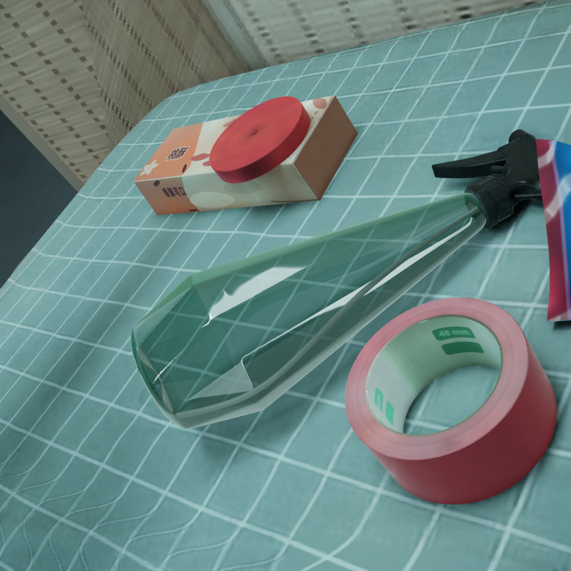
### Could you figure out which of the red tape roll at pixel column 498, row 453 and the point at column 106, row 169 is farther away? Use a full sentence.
Measured from the camera, the farther of the red tape roll at pixel column 498, row 453 and the point at column 106, row 169 is the point at column 106, row 169.

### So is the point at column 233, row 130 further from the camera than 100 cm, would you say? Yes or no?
no

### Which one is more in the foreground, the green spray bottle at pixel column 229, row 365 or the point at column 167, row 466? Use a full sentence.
Of the green spray bottle at pixel column 229, row 365 and the point at column 167, row 466, the camera is closer to the green spray bottle at pixel column 229, row 365.

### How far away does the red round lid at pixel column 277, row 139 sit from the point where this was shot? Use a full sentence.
The red round lid at pixel column 277, row 139 appears at a camera distance of 61.5 cm.

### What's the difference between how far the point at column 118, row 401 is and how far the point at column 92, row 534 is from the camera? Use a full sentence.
The distance from the camera to the point at column 118, row 401 minus the distance to the point at column 92, row 534 comes out to 8.8 cm.

